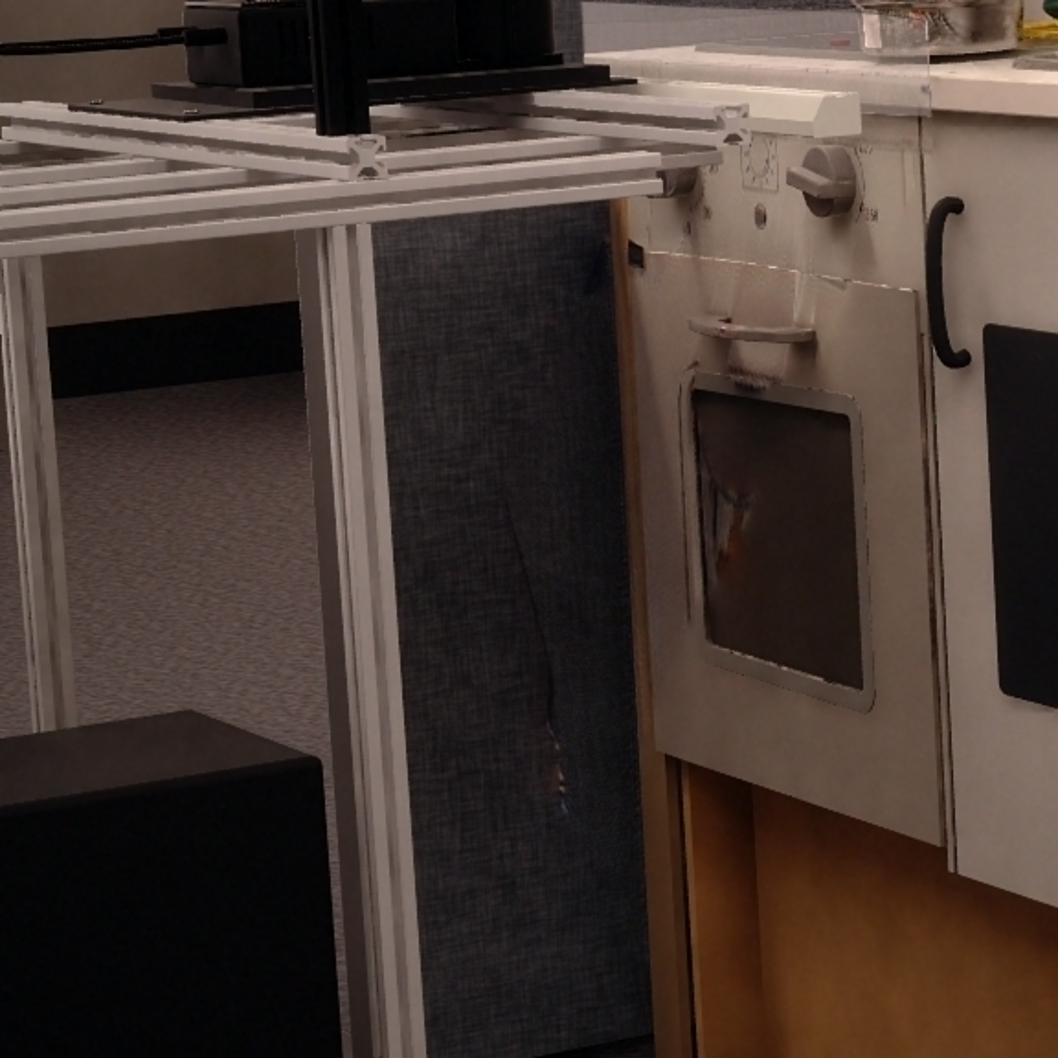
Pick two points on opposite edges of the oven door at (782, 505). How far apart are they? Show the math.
Physical size ≈ 31.0 cm
Endpoints: (771, 266), (797, 798)
Size in pixels = √((797 − 771)² + (798 − 266)²) = 533 px
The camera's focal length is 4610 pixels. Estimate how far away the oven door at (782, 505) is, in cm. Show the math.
Distance = focal length × physical size / size in pixels = 4610 × 31.0 / 533 = 268.1 cm
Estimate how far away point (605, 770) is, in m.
2.93
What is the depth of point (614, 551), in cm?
291.7
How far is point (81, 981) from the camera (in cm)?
214.4
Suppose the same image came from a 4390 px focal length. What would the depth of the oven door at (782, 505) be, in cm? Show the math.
Distance = focal length × physical size / size in pixels = 4390 × 31.0 / 533 = 255.3 cm
